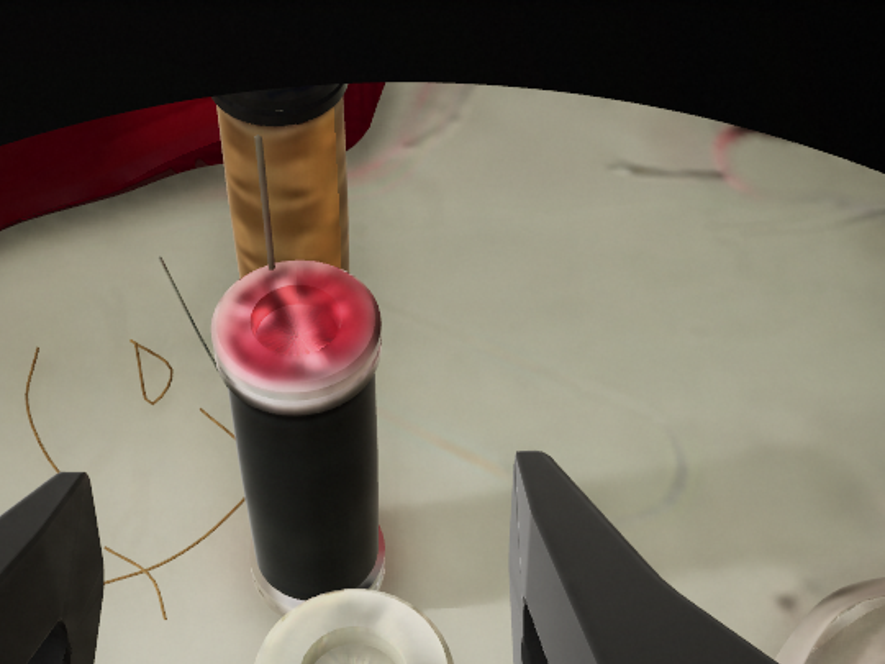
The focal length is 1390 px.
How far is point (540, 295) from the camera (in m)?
0.235
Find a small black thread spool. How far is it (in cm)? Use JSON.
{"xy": [307, 340], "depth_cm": 16.0}
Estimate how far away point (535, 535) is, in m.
0.111
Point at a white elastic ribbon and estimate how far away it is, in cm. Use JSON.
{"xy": [879, 595], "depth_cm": 19.4}
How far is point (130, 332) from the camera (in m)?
0.230
